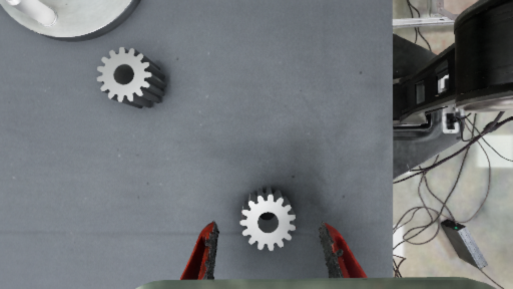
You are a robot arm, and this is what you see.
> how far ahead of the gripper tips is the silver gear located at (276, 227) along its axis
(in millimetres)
16 millimetres.
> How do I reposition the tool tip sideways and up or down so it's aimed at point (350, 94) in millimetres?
Right by 74 millimetres, up by 63 millimetres.
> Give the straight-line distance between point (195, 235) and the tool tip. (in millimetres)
80 millimetres.
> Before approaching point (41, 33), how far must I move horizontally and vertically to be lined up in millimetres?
Left by 191 millimetres, up by 110 millimetres.
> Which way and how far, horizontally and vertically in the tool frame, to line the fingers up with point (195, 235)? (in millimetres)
Left by 61 millimetres, down by 44 millimetres.
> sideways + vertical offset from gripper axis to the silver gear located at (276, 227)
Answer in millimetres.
Right by 7 millimetres, down by 18 millimetres.
